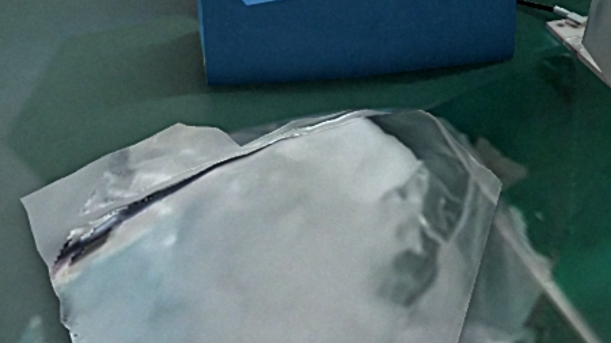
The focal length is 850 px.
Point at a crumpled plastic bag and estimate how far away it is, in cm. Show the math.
Position in the image: (279, 262)
Opposite edges: (39, 252), (480, 261)
Apparent span = sqrt((480 - 39)**2 + (261 - 252)**2) = 441 px
Actual span ~ 19.4 cm
Depth = focal length * actual span / apparent span = 850 * 19.4 / 441 = 37.4 cm
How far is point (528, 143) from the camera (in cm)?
46.0
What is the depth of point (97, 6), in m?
0.56
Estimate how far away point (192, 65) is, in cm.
51.1
